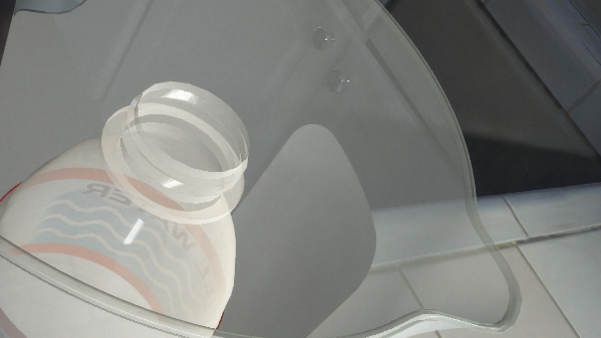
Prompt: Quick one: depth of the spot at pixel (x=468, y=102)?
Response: 95 cm

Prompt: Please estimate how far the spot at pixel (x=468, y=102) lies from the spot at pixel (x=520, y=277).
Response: 45 cm

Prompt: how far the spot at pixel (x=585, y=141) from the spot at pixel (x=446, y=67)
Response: 20 cm

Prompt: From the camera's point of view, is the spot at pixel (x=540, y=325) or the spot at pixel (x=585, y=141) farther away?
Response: the spot at pixel (x=585, y=141)

